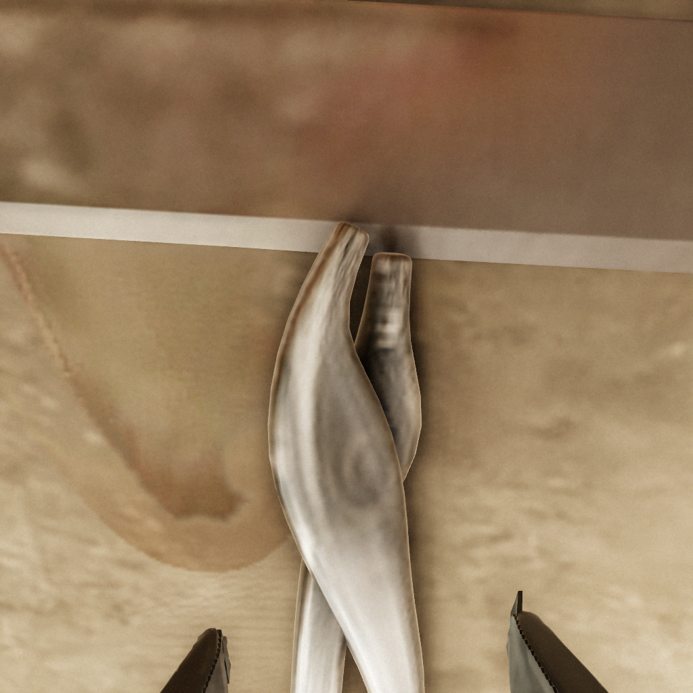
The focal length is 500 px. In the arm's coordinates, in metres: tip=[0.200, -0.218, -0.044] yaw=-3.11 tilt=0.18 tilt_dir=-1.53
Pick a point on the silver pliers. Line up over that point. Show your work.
Silver pliers: at (326, 450)
Going straight down, the gripper lands at: (367, 627)
Error right in the image ≈ -0.006 m
Error up in the image ≈ 0.038 m
Image right, in the arm's axes = (cos(yaw), sin(yaw)) = (cos(-3.11), sin(-3.11)) = (-1.000, -0.032)
Image up, in the arm's axes = (-sin(yaw), cos(yaw)) = (0.032, -1.000)
Move = error right · image right + error up · image up = -0.006 · (-1.000, -0.032) + 0.038 · (0.032, -1.000) = (0.007, -0.038) m
New position = tip + move = (0.200, -0.218) + (0.007, -0.038) = (0.207, -0.256) m
Length of the move = √(0.007² + (-0.038)²) = 0.039 m
Lined up to begin with (within 0.02 m)? 0.039 ≥ 0.02, so no
